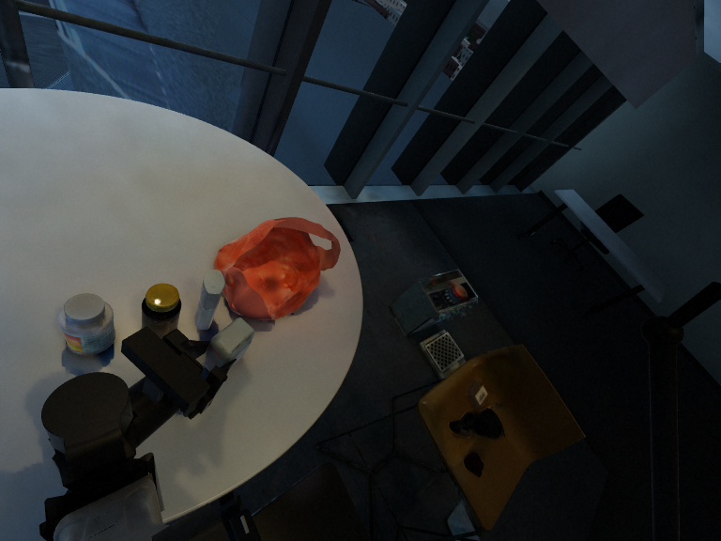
(1) Compare the orange-red bag at 269,286 with point 541,409: which one is closer to the camera?
Solution: orange-red bag at 269,286
(2) What's the distance to point 285,56 from the camera position? Answer in cm. Number only.
Solution: 158.8
(3) Tell me the distance between the camera and the lattice plate at 435,350. Answer in cm. Number only.
Solution: 225.7
(4) Guess how far the yellow chair at 528,393 is from the lens. Answer in cm. Number only.
Solution: 121.7
